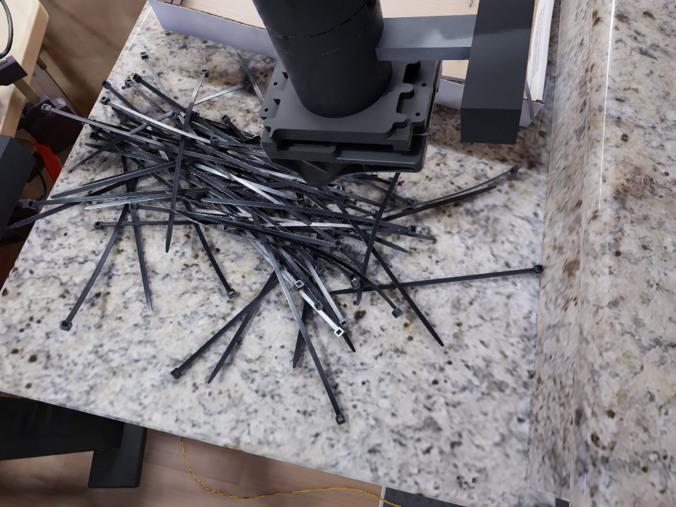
The zip tie at (277, 206) is at a depth of 41 centimetres.
Out of the spot at pixel (68, 385) and the spot at pixel (313, 57), closest to the camera is the spot at pixel (313, 57).
The camera's distance to the spot at pixel (628, 228) comes out to 31 centimetres.
The camera is separated from the spot at pixel (28, 94) by 56 centimetres.
